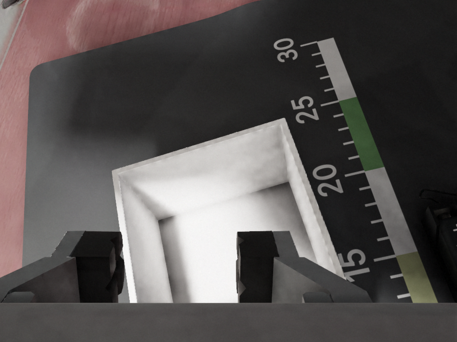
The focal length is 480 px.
**Gripper-to-surface at (140, 48) alignment offset, please.**
Left by 1.7 in, then up by 1.5 in

**The surface at (104, 183): nearer than 3 in to the end effector's fingertips? Answer yes or no.**
No

**How far forward is the surface at (48, 64), measured from the fingertips along where the gripper points?**
9.5 in

**how far left or right do the fingers have to go to be in line with the surface at (48, 64)**
Left by 4.4 in

**What forward distance along the gripper's axis separates the fingertips from the surface at (140, 48)?**
9.2 in

